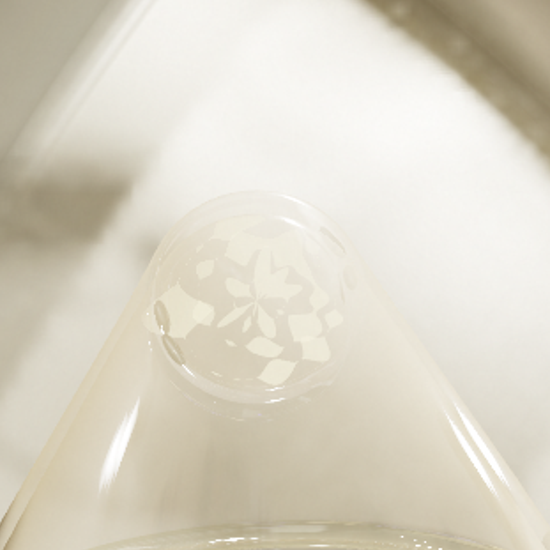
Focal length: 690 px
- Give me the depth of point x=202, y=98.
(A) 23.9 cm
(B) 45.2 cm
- (A) 23.9 cm
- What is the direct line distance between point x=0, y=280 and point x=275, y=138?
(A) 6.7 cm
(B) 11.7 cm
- (B) 11.7 cm
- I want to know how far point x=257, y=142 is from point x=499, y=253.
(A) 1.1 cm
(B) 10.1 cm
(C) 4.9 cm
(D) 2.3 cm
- (B) 10.1 cm
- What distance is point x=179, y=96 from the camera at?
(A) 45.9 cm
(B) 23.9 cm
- (B) 23.9 cm
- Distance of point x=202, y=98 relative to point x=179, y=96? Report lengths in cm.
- 0.8 cm
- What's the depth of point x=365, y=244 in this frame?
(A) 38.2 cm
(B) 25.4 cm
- (B) 25.4 cm
